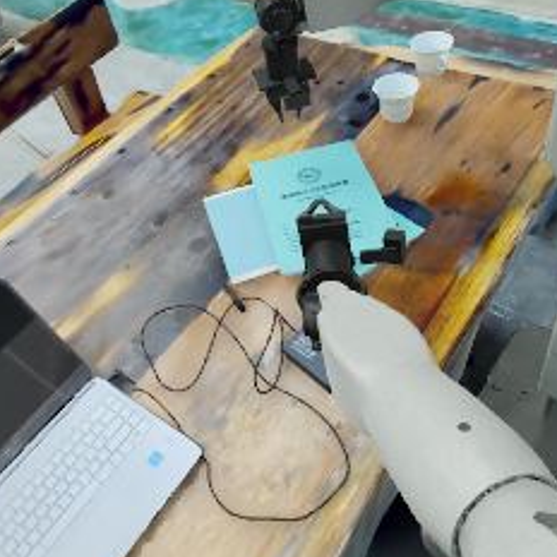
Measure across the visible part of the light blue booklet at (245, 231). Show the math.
True size ~ 9.1 cm
Endpoints: (218, 241), (266, 225)
Size in pixels = sqrt((266 - 218)**2 + (241 - 225)**2) = 51 px
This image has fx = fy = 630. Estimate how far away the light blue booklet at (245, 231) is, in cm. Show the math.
Distance = focal length * true size / size in pixels = 630 * 9.1 / 51 = 112.4 cm
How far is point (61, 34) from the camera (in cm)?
187.8
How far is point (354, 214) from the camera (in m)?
1.106
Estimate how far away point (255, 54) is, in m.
1.568
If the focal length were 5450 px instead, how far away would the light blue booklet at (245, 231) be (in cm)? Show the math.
Distance = focal length * true size / size in pixels = 5450 * 9.1 / 51 = 972.5 cm
